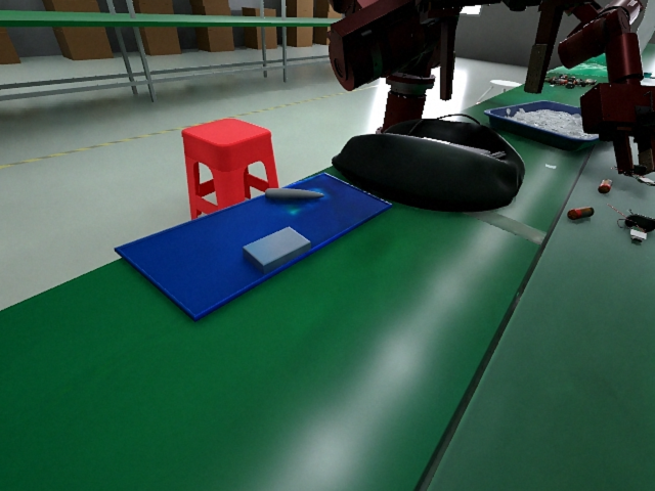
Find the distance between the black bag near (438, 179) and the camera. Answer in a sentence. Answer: That's 45.2 cm.
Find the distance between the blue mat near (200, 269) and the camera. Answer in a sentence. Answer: That's 33.3 cm.
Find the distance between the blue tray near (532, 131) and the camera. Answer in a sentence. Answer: That's 73.8 cm.
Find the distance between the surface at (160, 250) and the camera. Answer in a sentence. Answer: That's 35.4 cm.
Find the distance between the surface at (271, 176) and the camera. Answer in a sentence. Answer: That's 163.7 cm.
